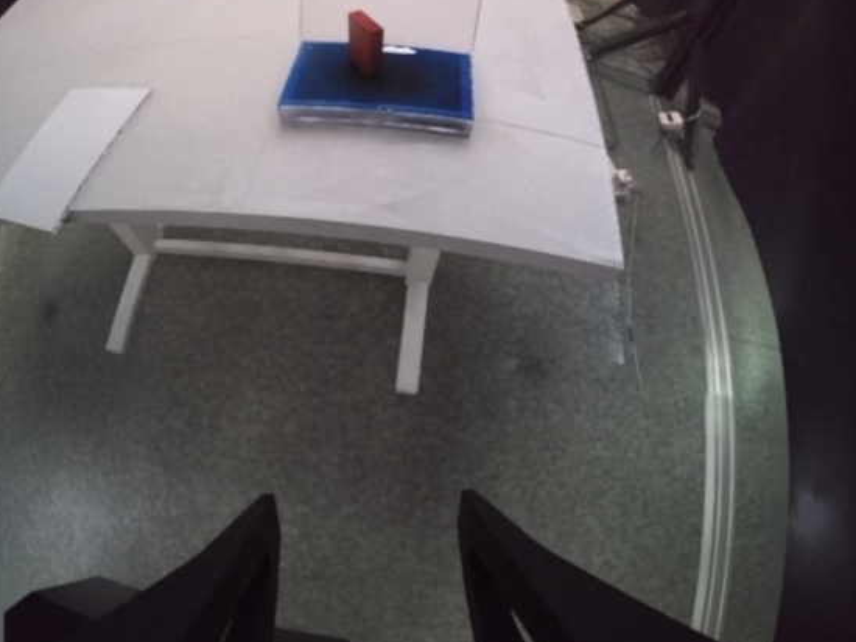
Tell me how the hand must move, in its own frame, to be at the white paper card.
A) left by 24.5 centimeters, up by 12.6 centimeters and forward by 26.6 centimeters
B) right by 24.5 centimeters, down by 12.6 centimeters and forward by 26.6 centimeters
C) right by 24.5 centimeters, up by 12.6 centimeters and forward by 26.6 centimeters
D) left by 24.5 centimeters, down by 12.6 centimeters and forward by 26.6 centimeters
A
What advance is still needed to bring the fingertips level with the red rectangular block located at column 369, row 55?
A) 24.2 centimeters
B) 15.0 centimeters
A
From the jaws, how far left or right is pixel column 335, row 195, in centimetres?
Left by 1.7 centimeters.
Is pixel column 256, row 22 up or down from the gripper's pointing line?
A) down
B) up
B
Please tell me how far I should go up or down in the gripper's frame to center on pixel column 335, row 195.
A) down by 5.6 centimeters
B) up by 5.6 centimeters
B
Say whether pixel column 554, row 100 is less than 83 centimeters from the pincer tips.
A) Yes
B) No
A
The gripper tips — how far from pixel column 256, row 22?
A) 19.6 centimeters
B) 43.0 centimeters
B
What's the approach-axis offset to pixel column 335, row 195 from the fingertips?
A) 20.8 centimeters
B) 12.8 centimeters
A
